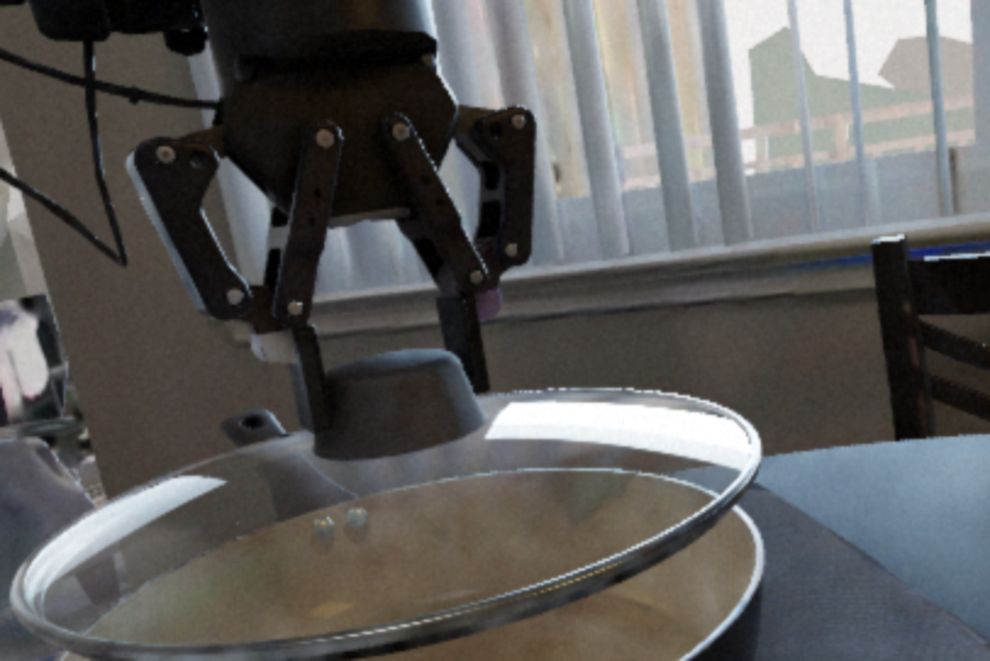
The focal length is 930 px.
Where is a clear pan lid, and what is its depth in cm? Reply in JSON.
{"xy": [447, 535], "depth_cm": 26.7}
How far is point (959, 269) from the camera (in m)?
0.79
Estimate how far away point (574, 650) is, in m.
0.43
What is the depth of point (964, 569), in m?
0.48
